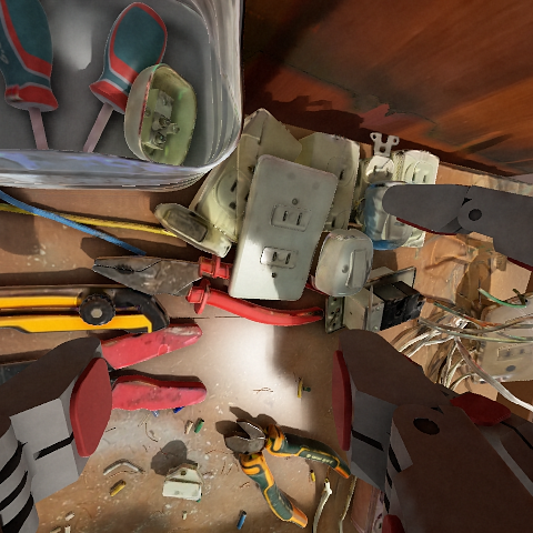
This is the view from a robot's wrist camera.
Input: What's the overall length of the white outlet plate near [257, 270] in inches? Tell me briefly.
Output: Best guess, 4.4 in.
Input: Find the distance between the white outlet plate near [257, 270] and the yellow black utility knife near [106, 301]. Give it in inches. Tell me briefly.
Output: 4.5 in or so.
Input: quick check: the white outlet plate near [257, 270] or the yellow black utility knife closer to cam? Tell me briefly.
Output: The yellow black utility knife is nearer the lens.
